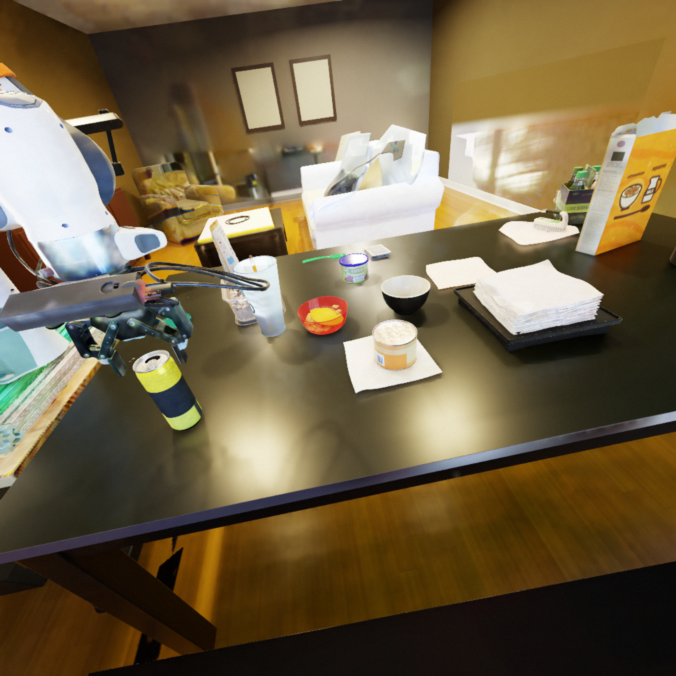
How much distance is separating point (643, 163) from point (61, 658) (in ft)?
6.726

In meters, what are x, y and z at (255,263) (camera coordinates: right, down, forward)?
(-0.191, -0.173, 0.726)

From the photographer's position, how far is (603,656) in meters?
0.470

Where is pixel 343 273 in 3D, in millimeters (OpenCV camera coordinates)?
(17, -191, 937)

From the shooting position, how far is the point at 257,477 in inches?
18.05

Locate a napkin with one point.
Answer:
(377, 376)

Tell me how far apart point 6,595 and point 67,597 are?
0.225 meters

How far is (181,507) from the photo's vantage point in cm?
43.5

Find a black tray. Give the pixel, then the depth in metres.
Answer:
(471, 303), 0.704 metres

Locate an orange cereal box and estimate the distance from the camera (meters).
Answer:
(645, 161), 0.783 meters

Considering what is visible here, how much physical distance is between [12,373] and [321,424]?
0.694m

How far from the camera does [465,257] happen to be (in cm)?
99.4

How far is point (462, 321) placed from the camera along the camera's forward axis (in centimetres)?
71.4

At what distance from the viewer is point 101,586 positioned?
0.549 m

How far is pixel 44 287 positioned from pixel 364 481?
18.28 inches

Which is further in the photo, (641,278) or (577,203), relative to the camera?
(577,203)

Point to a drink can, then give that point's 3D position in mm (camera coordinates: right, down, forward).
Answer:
(186,407), at (-253, 116, 526)

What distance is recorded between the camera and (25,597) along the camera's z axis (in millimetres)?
1030

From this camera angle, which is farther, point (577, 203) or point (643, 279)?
point (577, 203)

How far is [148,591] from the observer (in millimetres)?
654
